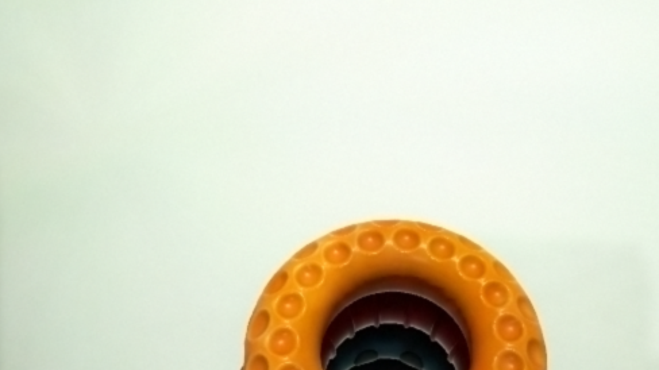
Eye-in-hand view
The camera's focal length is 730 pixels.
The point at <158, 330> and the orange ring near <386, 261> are 11.7 cm apart.
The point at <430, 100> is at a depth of 36.7 cm.
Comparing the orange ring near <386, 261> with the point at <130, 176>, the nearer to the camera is the orange ring near <386, 261>.
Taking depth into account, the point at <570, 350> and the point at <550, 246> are 4.8 cm apart.
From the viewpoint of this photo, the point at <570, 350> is 28.6 cm away.
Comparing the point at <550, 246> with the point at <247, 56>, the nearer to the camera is the point at <550, 246>.
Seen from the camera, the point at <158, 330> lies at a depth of 29.8 cm.
